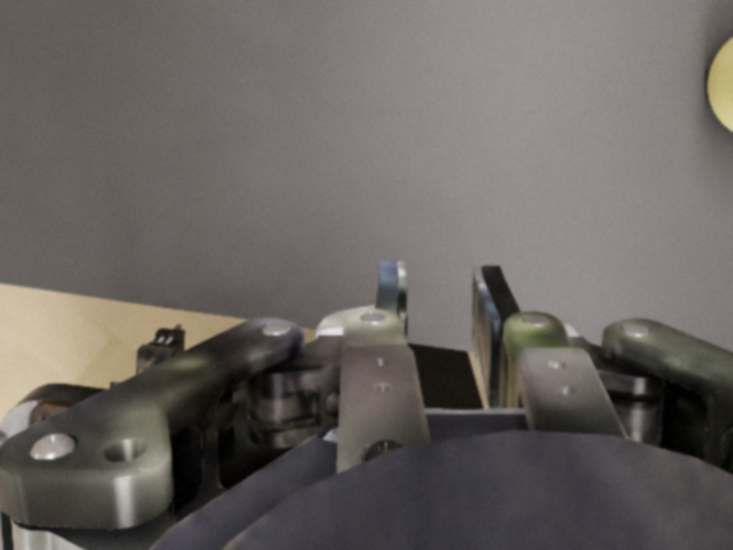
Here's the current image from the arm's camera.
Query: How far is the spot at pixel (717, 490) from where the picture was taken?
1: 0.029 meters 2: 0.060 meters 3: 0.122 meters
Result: 2: 0.060 meters
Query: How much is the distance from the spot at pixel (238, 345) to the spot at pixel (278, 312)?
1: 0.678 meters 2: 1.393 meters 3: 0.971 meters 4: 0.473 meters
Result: 4: 0.473 meters
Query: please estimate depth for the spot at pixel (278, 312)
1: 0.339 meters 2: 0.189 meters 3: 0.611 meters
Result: 3: 0.611 meters
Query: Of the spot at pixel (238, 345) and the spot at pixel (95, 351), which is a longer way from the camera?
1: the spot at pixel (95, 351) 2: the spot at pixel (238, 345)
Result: 1: the spot at pixel (95, 351)
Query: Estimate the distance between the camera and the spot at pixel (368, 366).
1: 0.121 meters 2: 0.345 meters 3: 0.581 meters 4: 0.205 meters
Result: 1: 0.121 meters
